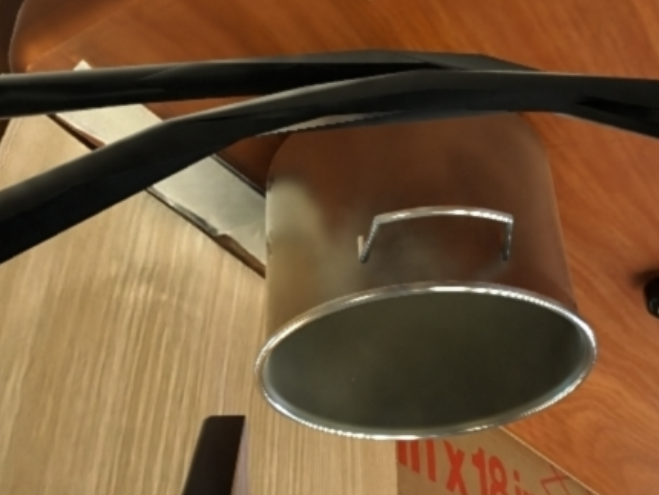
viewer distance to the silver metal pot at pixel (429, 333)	0.311 meters
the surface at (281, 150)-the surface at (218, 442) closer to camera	the surface at (218, 442)
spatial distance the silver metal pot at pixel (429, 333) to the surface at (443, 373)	0.016 meters
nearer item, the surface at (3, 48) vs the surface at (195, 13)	the surface at (195, 13)
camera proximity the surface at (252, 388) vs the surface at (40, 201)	the surface at (40, 201)
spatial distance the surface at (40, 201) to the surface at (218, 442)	0.087 meters
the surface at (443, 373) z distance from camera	0.301 meters
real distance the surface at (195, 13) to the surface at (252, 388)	0.139 meters
